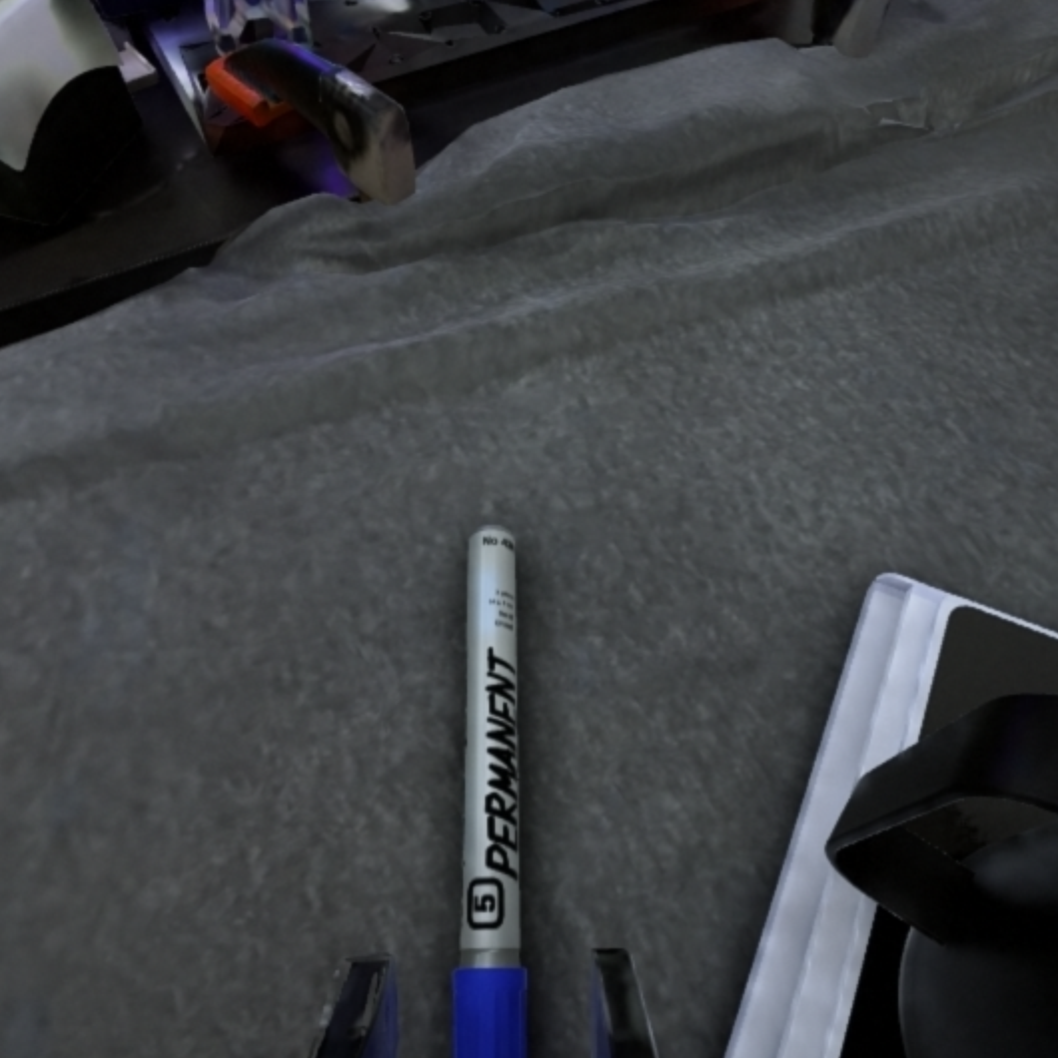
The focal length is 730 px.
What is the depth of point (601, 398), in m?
0.250
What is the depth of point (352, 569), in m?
0.218
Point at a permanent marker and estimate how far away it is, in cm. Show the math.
Location: (482, 775)
Edge pixels: (490, 525), (490, 967)
Span in pixels = 967 − 525 = 442 px
Physical span ≈ 11.4 cm
Distance = focal length × physical span ÷ span in pixels = 730 × 11.4 ÷ 442 = 18.8 cm
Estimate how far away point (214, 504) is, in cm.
23.0
